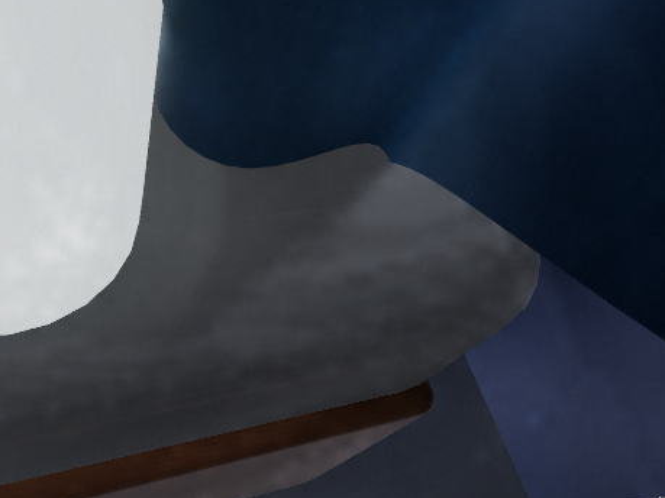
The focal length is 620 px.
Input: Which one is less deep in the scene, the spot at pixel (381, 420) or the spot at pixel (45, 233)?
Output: The spot at pixel (45, 233)
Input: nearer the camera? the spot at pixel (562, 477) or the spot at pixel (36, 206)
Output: The spot at pixel (36, 206)
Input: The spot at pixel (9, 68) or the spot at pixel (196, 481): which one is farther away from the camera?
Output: The spot at pixel (196, 481)
